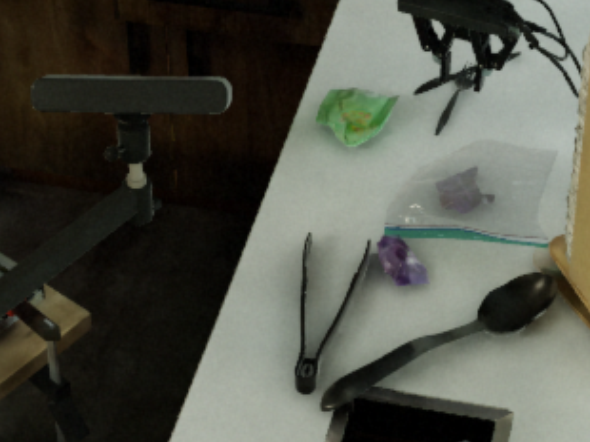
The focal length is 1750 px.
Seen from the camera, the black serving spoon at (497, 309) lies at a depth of 1.9 meters.
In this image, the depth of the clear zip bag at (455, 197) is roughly 2.0 meters.
